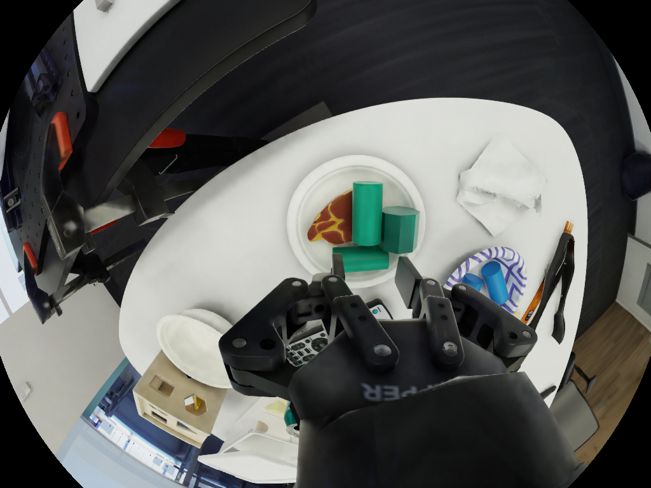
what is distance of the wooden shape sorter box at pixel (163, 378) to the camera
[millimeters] 279
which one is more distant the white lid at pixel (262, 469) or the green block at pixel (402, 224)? white lid
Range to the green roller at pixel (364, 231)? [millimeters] 223
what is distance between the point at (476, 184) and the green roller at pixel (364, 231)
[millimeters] 147
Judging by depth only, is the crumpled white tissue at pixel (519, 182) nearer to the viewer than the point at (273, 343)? No.
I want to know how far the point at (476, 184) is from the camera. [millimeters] 227
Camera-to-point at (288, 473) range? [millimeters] 347
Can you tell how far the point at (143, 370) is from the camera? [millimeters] 427
